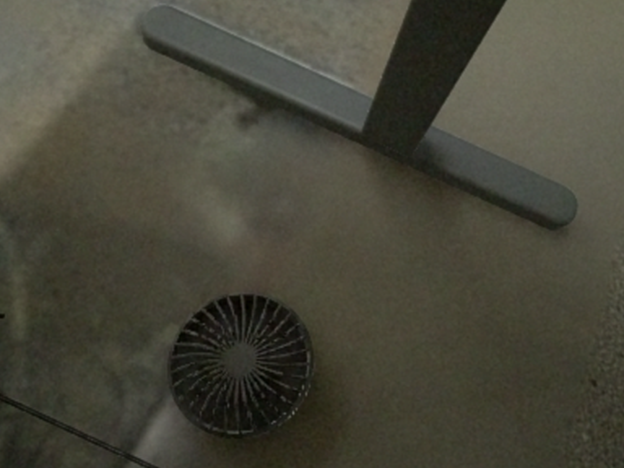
depth at the dark round ribbed disc located at 226,372: 571 mm
the surface at 535,216 or the surface at 20,436 in front: the surface at 20,436
measured depth of the surface at 116,143: 718 mm
the dark round ribbed disc located at 226,372 ↔ the surface at 403,255 distance: 281 mm
range to the surface at 46,262: 656 mm
the surface at 567,121 camera distance: 820 mm
estimated depth of the surface at 491,194: 725 mm
range the surface at 567,121 to the surface at 535,216: 205 mm
